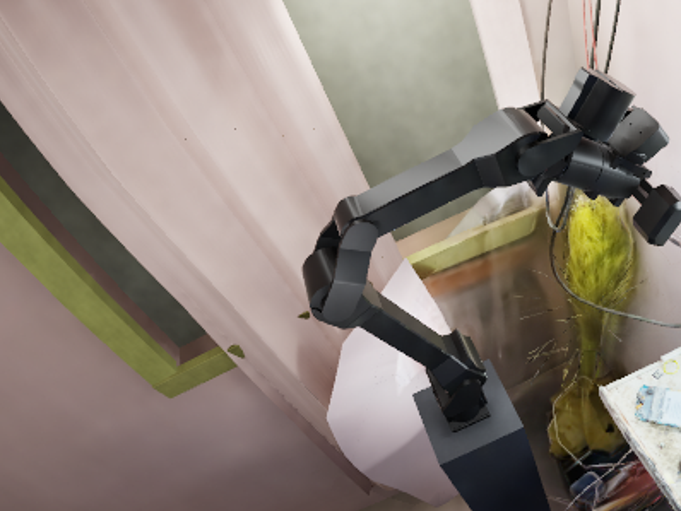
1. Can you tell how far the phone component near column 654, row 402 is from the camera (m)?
I'd say 0.732 m.
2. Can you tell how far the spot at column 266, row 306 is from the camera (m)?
I'd say 1.038 m.
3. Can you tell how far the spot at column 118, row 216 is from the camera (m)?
I'd say 0.841 m.
